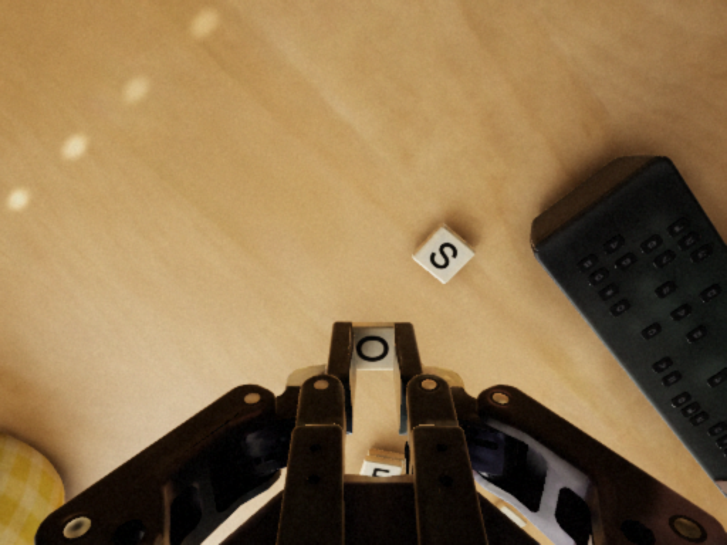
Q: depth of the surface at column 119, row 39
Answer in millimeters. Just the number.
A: 171
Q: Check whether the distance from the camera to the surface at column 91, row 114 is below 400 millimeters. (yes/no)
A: Yes.
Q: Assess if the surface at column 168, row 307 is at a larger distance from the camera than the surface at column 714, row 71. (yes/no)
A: Yes.
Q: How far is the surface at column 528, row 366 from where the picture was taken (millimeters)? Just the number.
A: 225
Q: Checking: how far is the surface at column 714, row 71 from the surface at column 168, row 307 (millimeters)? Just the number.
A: 229
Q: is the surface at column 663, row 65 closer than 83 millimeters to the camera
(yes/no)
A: No.
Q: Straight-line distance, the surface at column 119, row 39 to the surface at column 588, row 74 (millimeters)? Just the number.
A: 165
